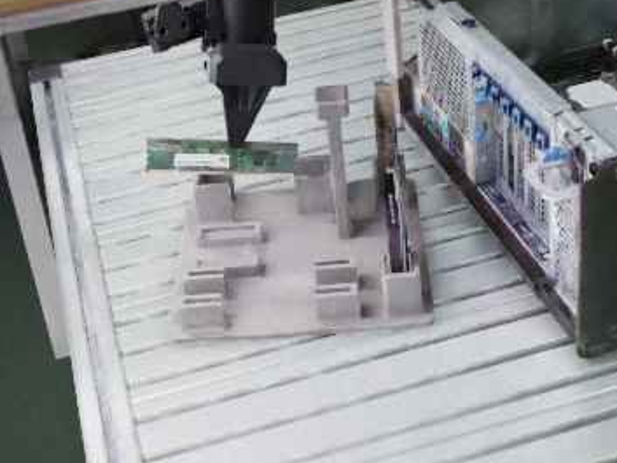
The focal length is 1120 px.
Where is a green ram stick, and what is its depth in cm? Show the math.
Pixel: (233, 159)
Edge pixels: (148, 154), (295, 160)
Span in the image = sqrt((295 - 148)^2 + (160 - 154)^2) = 147 px
True span: about 12.9 cm
Distance = focal length * true span / span in the image = 1120 * 12.9 / 147 = 98.3 cm
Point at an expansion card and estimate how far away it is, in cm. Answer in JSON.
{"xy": [387, 137], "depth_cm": 99.2}
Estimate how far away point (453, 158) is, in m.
1.068
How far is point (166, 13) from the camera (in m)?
0.909
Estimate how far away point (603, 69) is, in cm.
116.7
